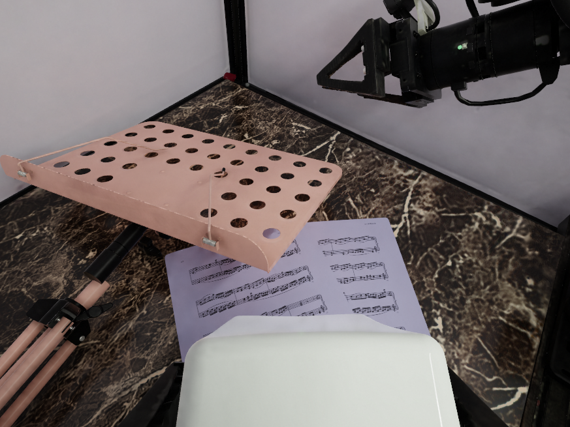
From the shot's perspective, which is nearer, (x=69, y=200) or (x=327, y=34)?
(x=69, y=200)

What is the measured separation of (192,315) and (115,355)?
0.091 meters

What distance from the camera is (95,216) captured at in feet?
1.738

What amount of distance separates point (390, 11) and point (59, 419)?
0.536 metres

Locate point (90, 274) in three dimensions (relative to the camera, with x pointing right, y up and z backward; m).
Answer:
(-0.215, -0.067, -0.400)

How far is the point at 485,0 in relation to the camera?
28.4 centimetres

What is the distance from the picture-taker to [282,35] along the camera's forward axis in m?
0.717

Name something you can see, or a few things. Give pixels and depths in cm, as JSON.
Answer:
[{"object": "pink music stand", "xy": [165, 189], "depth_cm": 47.1}]

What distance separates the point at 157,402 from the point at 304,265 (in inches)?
16.05

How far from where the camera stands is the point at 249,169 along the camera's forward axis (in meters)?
0.523

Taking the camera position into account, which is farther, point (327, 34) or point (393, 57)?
point (327, 34)

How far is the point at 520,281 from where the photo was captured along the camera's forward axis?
1.578ft

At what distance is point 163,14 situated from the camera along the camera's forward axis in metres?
0.625

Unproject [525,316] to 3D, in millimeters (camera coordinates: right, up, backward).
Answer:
(312, -134, -449)

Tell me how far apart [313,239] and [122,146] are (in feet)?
1.127

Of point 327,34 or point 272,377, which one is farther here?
point 327,34

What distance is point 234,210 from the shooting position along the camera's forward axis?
43.4 centimetres

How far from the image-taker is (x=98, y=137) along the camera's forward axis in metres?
0.647
